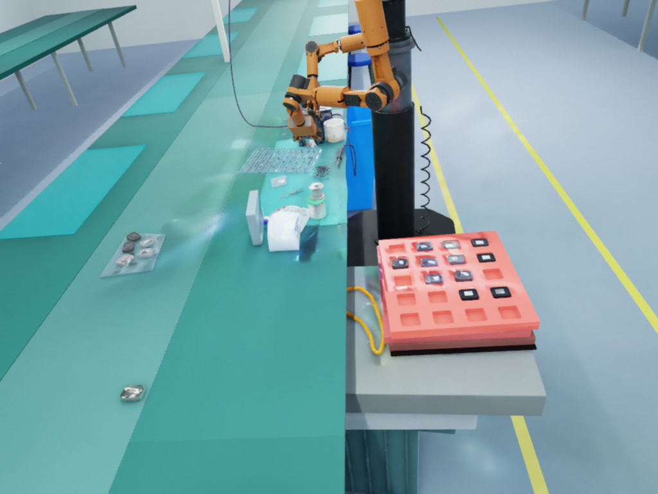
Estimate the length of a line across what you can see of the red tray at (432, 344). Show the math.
Real size ≈ 36.9 cm
Edge pixels: (390, 350), (535, 337)
Apparent size = √((535 − 390)² + (350 − 337)²) = 146 px
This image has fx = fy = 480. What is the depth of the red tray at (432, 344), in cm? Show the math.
Distance from the camera = focal length × real size / apparent size = 480 × 36.9 / 146 = 121.3 cm
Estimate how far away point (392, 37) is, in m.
1.54
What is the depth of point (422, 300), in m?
1.30
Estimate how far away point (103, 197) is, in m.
1.92
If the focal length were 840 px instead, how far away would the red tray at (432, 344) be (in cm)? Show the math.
Distance from the camera = focal length × real size / apparent size = 840 × 36.9 / 146 = 212.3 cm
